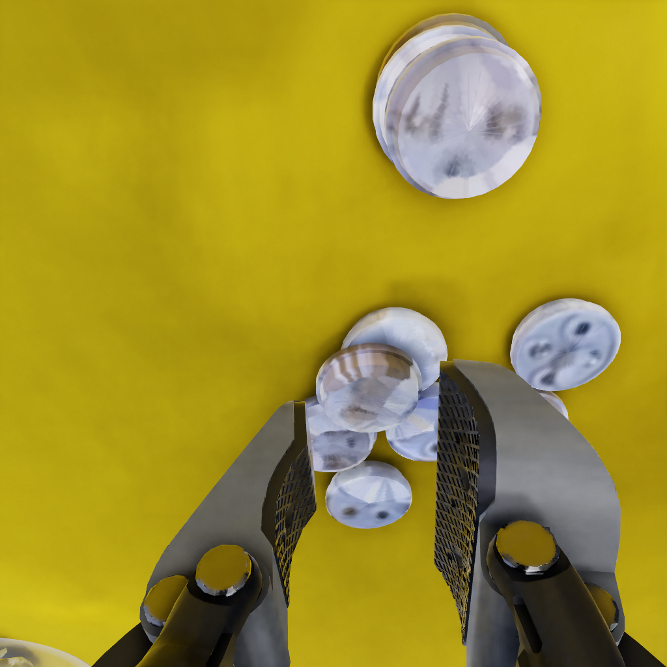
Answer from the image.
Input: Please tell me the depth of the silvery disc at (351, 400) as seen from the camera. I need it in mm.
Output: Roughly 133 mm.
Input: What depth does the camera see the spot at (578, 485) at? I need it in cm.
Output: I'd estimate 8.0 cm.
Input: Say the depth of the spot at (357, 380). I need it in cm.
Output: It's about 12.9 cm away.
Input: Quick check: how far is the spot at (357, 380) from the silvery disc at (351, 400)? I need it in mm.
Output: Around 7 mm, point to point.
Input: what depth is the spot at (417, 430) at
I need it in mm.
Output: Approximately 149 mm.
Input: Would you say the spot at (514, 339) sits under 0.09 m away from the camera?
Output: No
